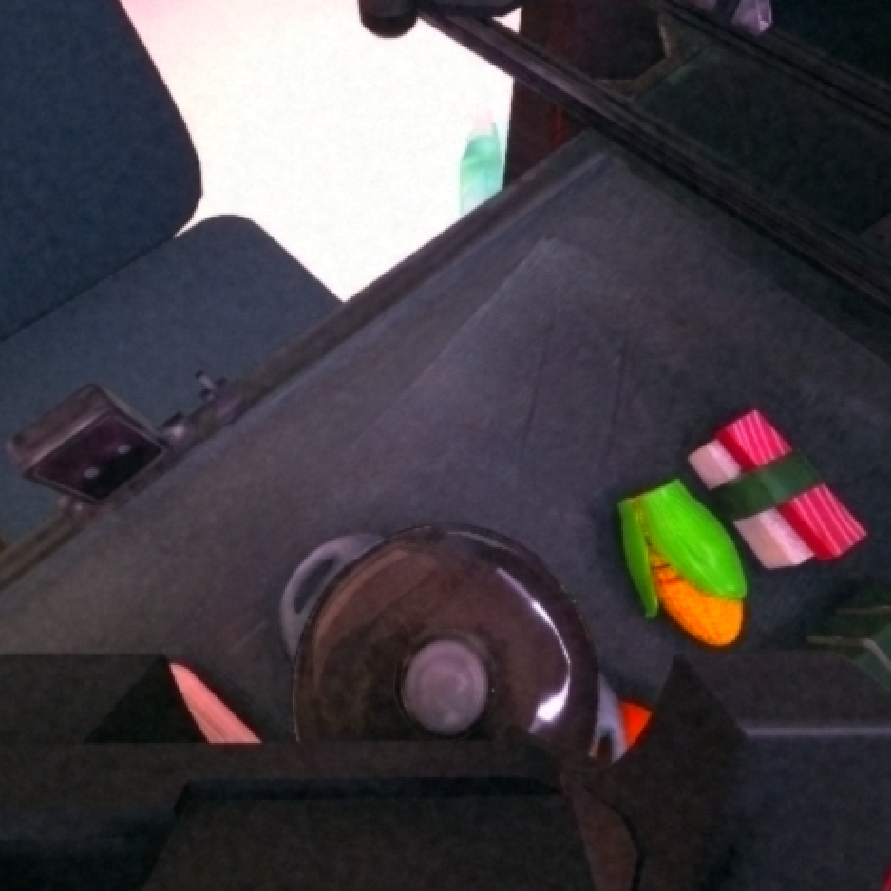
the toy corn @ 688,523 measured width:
1.2 inches
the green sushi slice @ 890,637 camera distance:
7.6 inches
